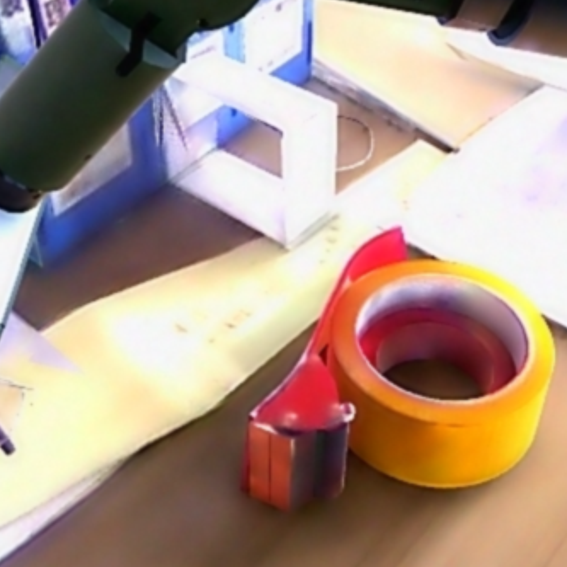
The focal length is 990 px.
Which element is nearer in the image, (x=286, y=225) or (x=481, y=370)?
(x=481, y=370)

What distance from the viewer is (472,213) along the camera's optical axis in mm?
656

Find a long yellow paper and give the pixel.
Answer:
[205,310]

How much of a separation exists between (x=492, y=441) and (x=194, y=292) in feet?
0.67

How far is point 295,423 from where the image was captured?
1.524 ft

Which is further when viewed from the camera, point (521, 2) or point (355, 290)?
point (355, 290)

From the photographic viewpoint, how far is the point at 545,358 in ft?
1.65

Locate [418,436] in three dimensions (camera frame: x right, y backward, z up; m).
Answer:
(0.064, -0.481, -0.072)

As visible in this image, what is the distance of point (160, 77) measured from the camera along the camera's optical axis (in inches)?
13.84

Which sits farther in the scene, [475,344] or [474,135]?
[474,135]

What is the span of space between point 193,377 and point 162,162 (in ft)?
0.59

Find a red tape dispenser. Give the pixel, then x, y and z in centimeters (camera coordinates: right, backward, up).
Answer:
(389, 435), at (5.1, -48.9, -7.3)

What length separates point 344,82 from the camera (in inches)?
30.28

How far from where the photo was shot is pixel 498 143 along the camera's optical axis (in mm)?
708

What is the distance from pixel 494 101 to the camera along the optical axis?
2.462 ft

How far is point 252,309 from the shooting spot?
0.59m

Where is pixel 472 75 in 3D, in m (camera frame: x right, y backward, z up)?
(0.150, -0.776, 0.164)

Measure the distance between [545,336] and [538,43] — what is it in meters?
0.18

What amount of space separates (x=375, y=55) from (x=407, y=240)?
225 millimetres
